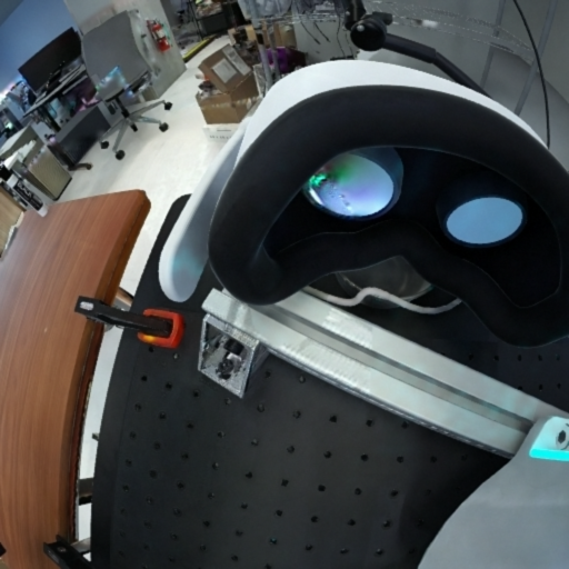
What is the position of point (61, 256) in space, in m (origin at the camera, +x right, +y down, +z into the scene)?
(-0.280, -0.036, 0.270)

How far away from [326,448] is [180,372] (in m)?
0.122

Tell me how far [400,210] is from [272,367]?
0.442 feet

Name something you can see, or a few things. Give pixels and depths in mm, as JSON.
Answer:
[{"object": "headset", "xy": [322, 189], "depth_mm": 131}]

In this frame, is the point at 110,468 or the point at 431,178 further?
the point at 110,468

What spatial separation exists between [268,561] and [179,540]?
0.071 m

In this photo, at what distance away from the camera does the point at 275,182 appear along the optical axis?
0.074 m

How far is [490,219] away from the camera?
114 millimetres

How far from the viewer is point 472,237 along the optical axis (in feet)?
0.436

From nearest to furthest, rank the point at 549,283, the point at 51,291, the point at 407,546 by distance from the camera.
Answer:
the point at 549,283, the point at 407,546, the point at 51,291

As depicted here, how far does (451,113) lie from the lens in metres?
0.063

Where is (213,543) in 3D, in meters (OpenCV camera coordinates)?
(-0.053, 0.193, 0.138)

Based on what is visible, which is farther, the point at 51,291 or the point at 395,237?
the point at 51,291

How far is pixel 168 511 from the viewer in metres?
0.151

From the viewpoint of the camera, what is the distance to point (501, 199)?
10.1 centimetres

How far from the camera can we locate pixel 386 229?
0.147 metres

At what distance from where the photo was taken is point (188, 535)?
14.2 centimetres

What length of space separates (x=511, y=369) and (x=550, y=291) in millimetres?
100
